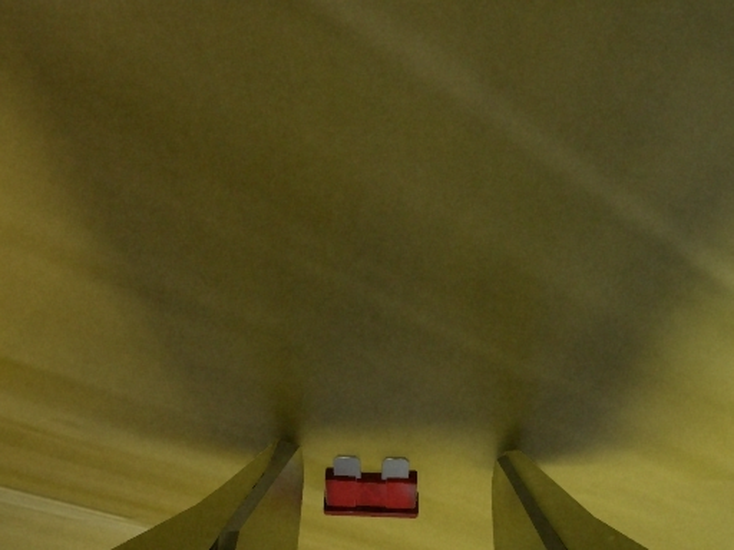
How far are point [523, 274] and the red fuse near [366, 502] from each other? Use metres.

0.08

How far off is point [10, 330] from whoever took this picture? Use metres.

0.11

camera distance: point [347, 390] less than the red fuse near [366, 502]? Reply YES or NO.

YES

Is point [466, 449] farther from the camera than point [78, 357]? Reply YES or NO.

YES

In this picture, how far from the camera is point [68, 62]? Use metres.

0.07

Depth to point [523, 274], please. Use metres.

0.10

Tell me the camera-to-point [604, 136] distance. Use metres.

0.08

